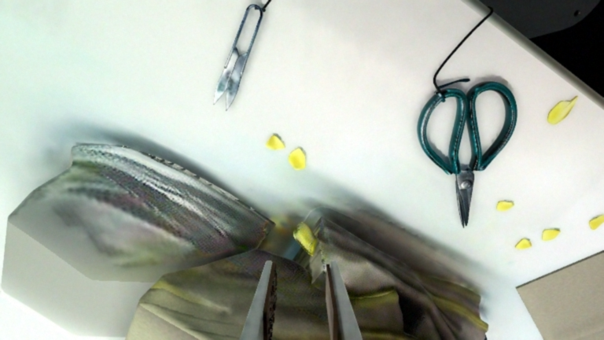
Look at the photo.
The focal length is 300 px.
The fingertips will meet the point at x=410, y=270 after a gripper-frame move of 144mm to the right, 106mm down and 193mm forward.
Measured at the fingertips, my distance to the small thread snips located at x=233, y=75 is 204mm.
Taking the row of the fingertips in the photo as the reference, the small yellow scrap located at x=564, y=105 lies above it.
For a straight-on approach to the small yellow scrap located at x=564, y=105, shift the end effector 272mm to the right and 108mm up.
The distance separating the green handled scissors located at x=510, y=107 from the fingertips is 273mm.
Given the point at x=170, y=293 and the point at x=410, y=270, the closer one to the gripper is the point at x=170, y=293.
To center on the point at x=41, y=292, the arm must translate left.
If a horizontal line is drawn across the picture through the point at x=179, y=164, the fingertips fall below it.
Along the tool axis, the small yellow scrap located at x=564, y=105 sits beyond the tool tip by 148mm.
